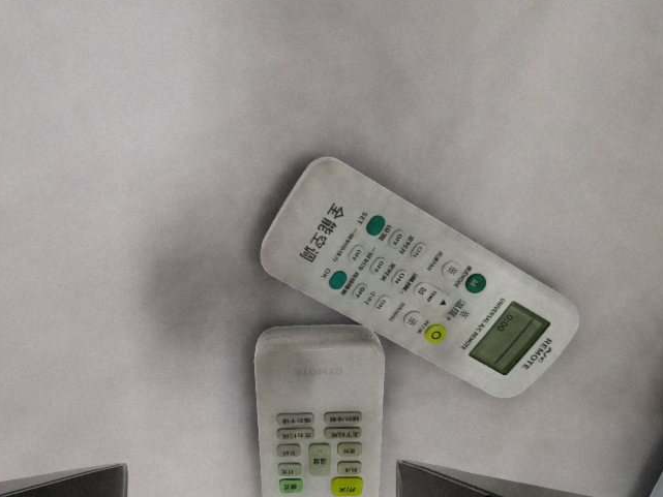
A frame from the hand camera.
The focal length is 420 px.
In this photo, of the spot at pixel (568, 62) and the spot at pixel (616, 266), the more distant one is the spot at pixel (616, 266).
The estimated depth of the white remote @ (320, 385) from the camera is 17.9 cm.
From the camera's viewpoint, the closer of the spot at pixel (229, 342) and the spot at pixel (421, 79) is the spot at pixel (421, 79).
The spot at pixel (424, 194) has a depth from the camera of 17.5 cm.
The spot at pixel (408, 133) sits 16.7 cm from the camera.
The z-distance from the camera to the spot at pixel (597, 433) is 22.4 cm.
